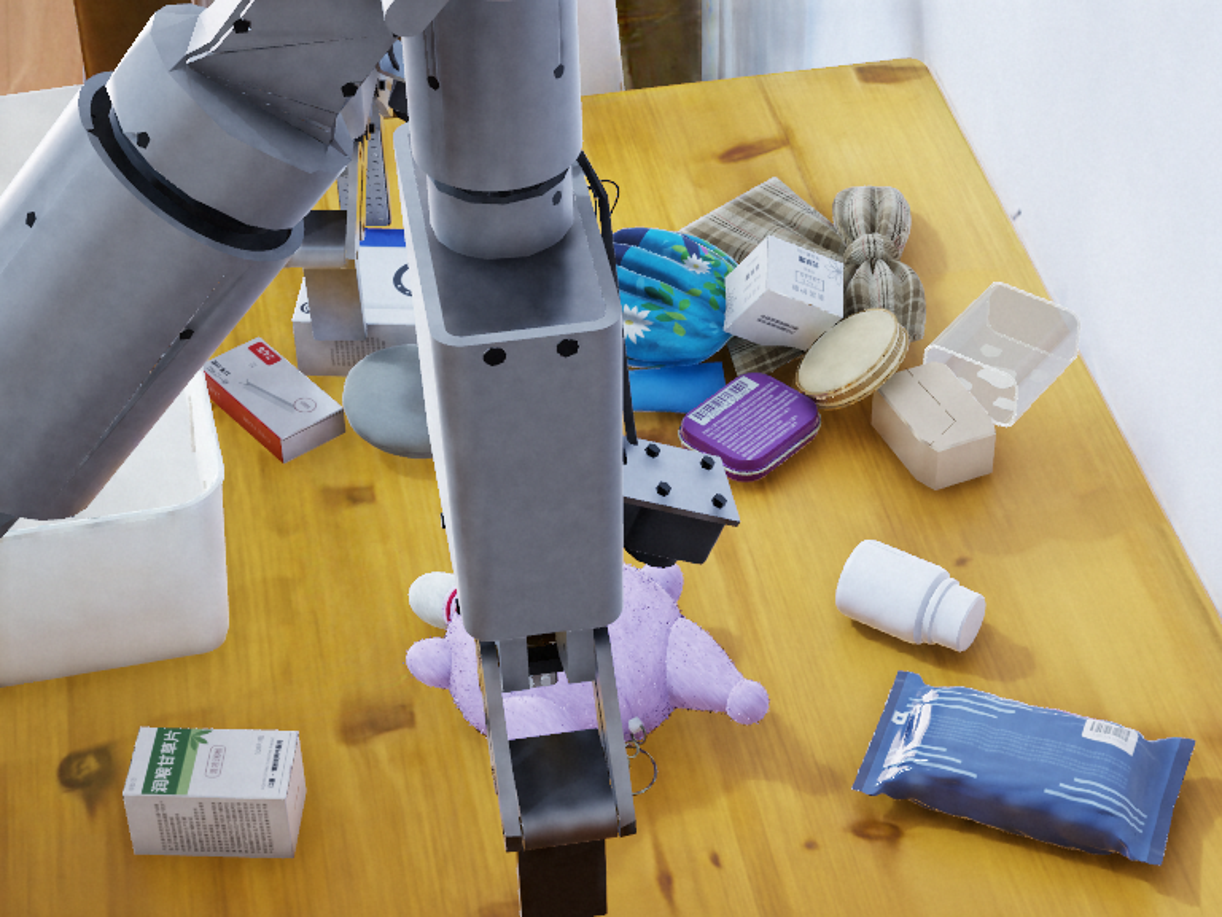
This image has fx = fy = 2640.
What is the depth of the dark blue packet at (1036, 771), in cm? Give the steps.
Real size ≈ 11.5 cm
Edges: (873, 732), (1173, 804)
Apparent size = √((1173 - 873)² + (804 - 732)²) = 309 px
Depth = focal length × real size / apparent size = 2640 × 11.5 / 309 = 98.3 cm
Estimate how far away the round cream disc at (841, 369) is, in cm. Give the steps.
Real size ≈ 5.2 cm
Edges: (812, 399), (895, 316)
Apparent size = √((895 - 812)² + (399 - 316)²) = 117 px
Depth = focal length × real size / apparent size = 2640 × 5.2 / 117 = 117.3 cm
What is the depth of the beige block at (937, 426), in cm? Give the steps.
Real size ≈ 4.2 cm
Edges: (899, 459), (973, 397)
Apparent size = √((973 - 899)² + (459 - 397)²) = 97 px
Depth = focal length × real size / apparent size = 2640 × 4.2 / 97 = 114.3 cm
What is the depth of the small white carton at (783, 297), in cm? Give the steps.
Real size ≈ 4.7 cm
Edges: (766, 345), (802, 248)
Apparent size = √((802 - 766)² + (345 - 248)²) = 103 px
Depth = focal length × real size / apparent size = 2640 × 4.7 / 103 = 120.5 cm
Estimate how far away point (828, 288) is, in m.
1.185
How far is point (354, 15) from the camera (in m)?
0.539
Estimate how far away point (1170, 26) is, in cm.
105.3
